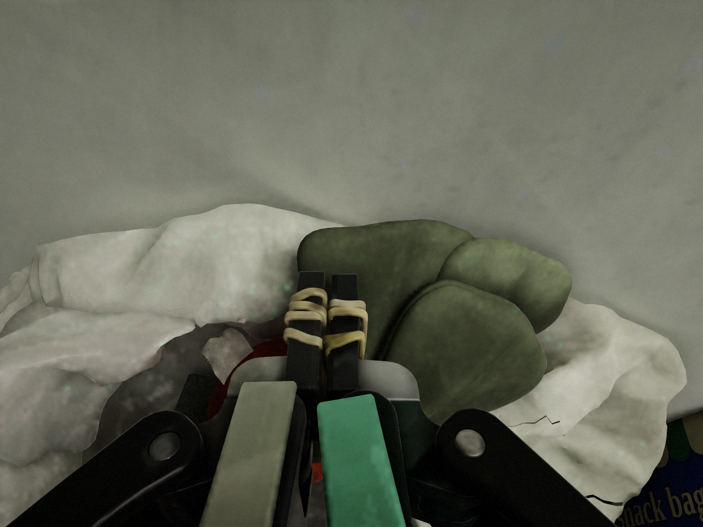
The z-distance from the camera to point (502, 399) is 15.3cm.
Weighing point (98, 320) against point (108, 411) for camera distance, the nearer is point (98, 320).
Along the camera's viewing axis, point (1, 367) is 12.3cm out.
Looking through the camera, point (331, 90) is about 12.9cm away.
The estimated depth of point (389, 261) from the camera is 13.6cm.
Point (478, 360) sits 13.6cm from the camera.
